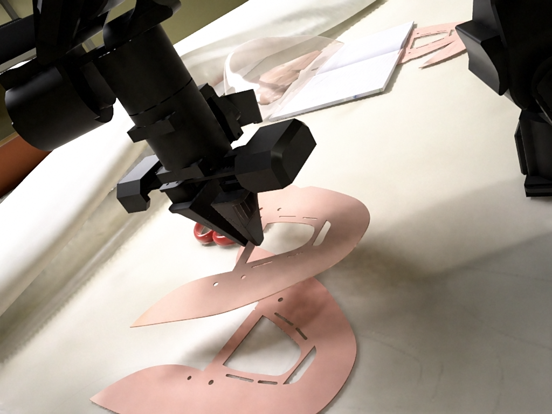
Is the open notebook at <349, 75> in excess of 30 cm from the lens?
Yes
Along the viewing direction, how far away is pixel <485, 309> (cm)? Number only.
33.1
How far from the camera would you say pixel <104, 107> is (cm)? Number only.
36.4
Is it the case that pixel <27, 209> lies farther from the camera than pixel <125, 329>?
Yes
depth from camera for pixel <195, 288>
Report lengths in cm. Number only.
42.2
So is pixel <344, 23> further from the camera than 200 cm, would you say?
No
